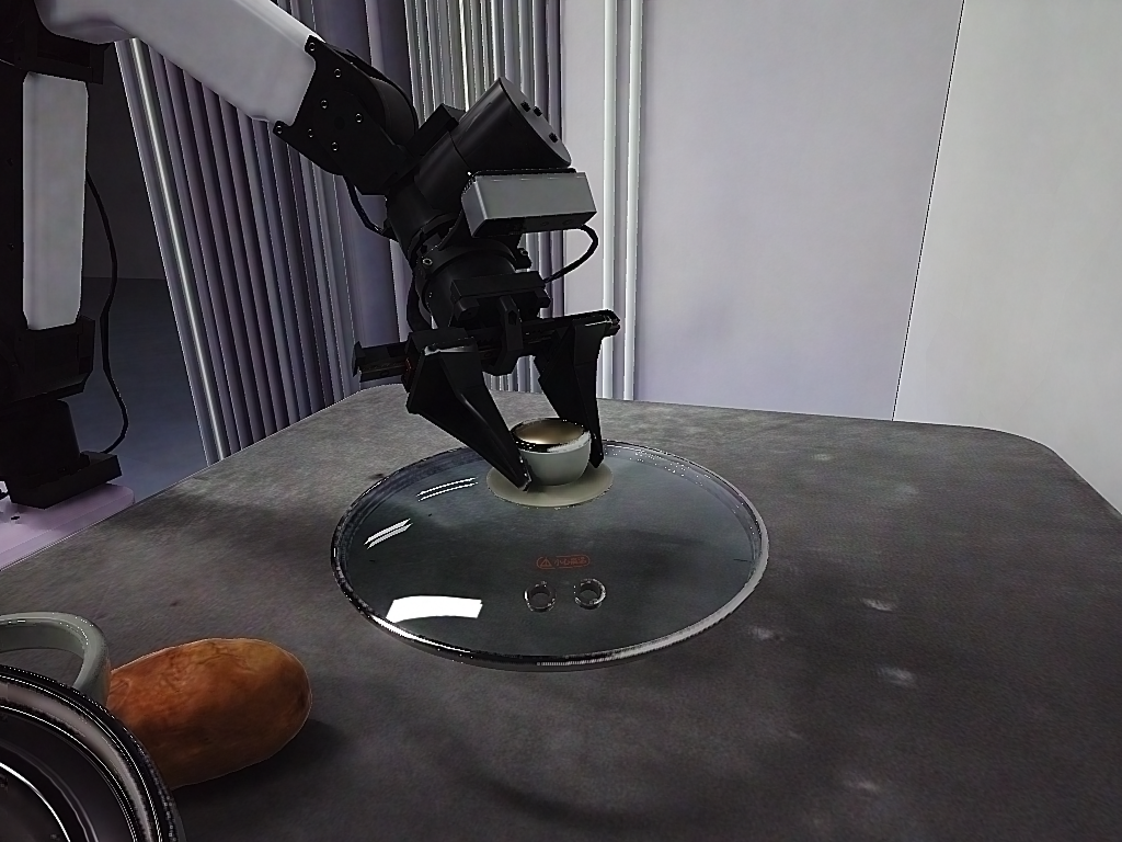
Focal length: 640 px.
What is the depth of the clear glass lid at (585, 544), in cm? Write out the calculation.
Actual size ~ 22.8 cm
Edge pixels: (330, 544), (768, 544)
Size in the image = 768 - 330 = 438 px
Distance = focal length * actual size / size in the image = 640 * 22.8 / 438 = 33.3 cm
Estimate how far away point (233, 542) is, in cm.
47.8
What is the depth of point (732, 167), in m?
1.271
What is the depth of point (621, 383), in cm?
148.7
